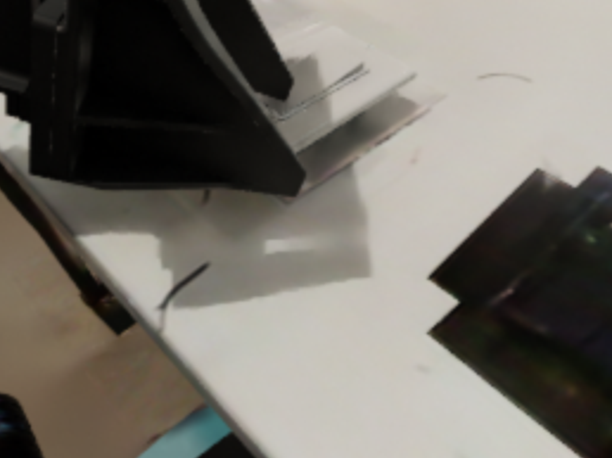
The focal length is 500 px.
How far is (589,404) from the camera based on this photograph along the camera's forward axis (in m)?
0.178

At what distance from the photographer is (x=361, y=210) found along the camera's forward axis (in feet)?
0.796

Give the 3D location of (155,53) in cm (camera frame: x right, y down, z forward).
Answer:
(-4.2, -5.0, 14.7)

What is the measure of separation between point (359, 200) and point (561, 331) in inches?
4.27

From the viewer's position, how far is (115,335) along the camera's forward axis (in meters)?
1.042

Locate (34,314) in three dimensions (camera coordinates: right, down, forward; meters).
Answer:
(-0.559, 0.182, 1.077)

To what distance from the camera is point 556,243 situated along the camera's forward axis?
0.747 ft

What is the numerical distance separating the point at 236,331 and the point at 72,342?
0.959 metres

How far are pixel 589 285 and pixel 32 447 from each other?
43.7 cm

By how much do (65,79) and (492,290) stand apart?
17.6 centimetres

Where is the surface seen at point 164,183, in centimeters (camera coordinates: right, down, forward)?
(-4.5, -1.4, 16.7)

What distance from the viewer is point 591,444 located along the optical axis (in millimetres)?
169

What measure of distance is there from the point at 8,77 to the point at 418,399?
171mm

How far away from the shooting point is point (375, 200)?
24.7 cm

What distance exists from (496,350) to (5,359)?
42.18 inches

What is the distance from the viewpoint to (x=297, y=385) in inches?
7.31

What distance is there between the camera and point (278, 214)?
241 mm

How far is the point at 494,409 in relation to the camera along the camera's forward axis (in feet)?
0.585
